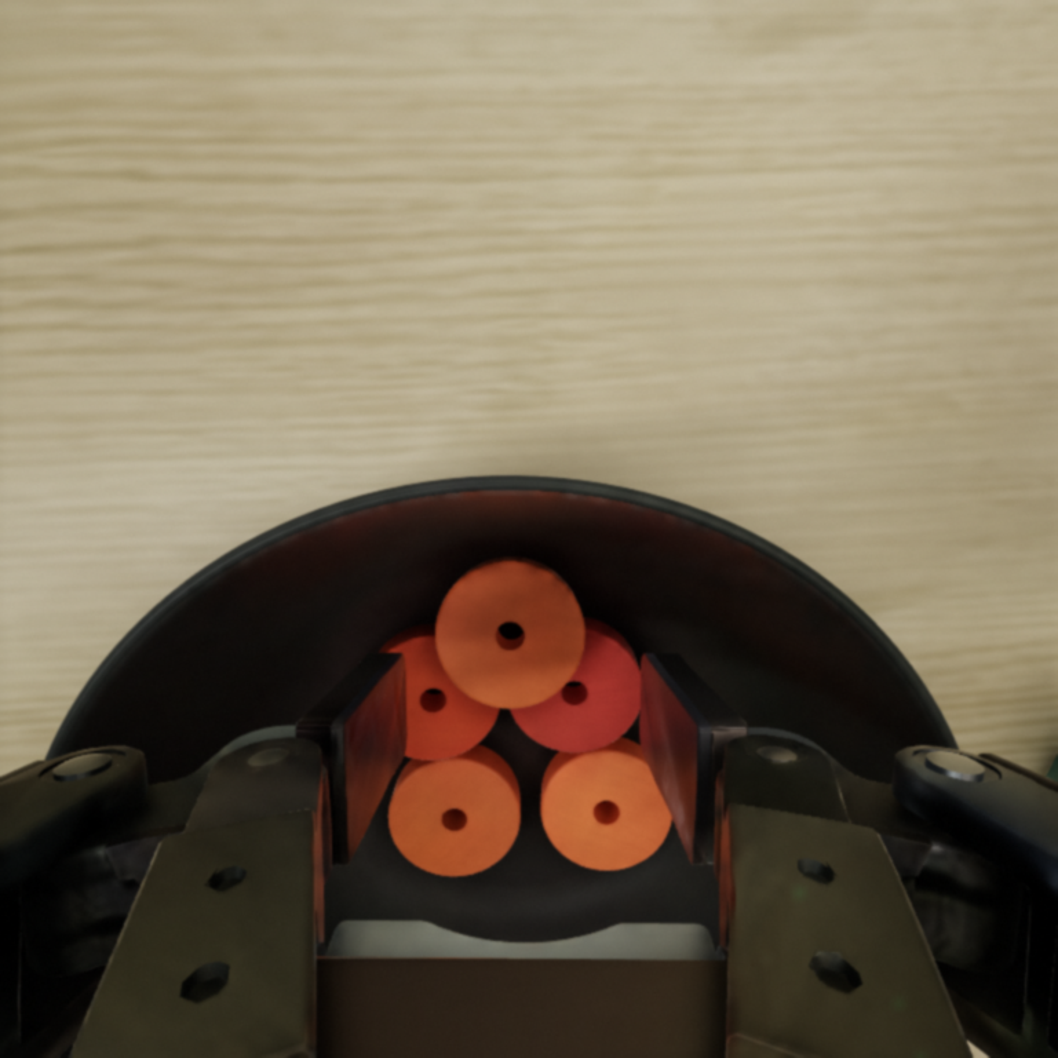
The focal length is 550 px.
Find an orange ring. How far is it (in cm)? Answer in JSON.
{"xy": [499, 679], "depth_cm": 13.2}
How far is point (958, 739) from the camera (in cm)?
16.6
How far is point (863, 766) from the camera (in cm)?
11.7
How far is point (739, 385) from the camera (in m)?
0.146
